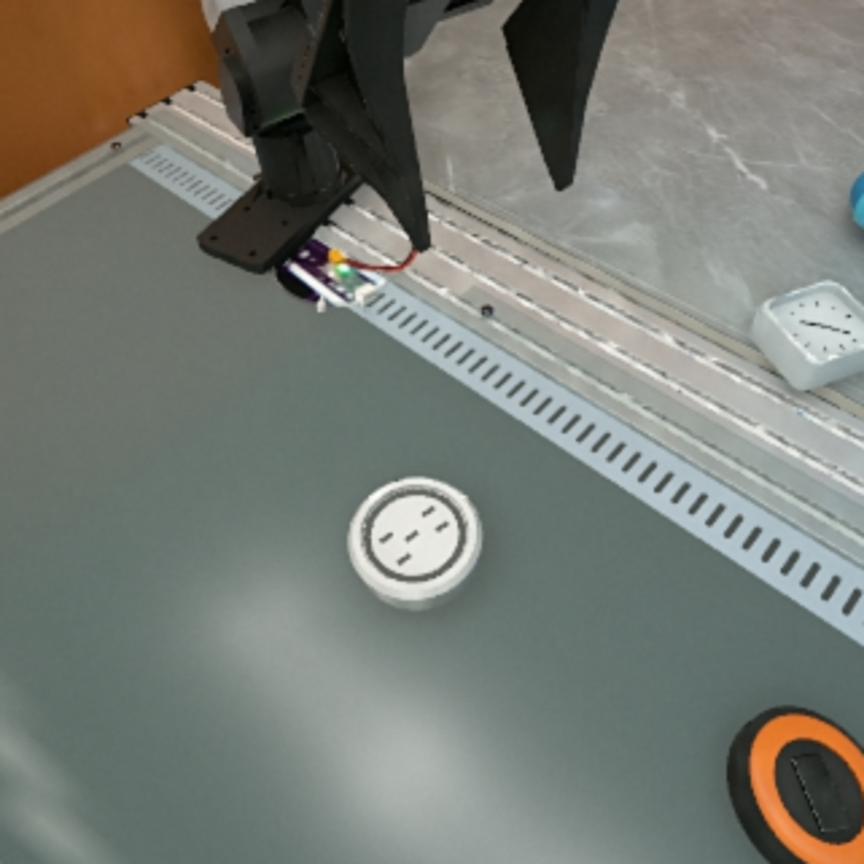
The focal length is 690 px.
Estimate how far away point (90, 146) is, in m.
0.67
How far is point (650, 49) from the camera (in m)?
0.67
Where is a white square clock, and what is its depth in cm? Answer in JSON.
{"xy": [849, 337], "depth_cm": 42.0}
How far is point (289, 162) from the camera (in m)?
0.52
